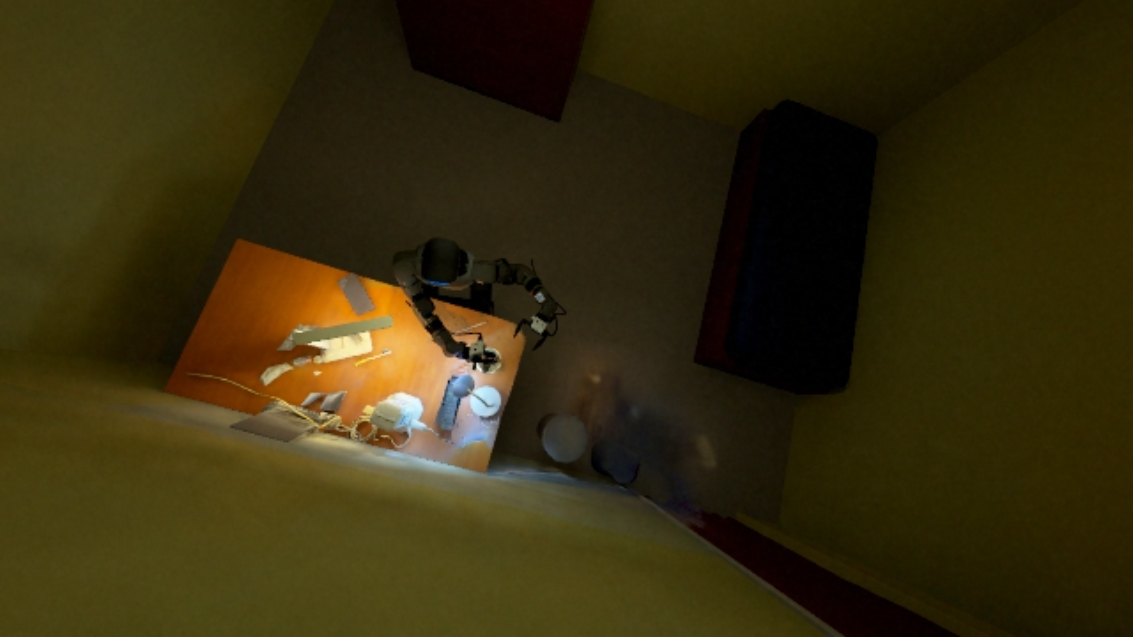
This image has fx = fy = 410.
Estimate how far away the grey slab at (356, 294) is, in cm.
171.8
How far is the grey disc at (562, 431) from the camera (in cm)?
197.1
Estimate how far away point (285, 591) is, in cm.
54.1
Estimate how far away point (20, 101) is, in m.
1.31
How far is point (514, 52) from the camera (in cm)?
229.5
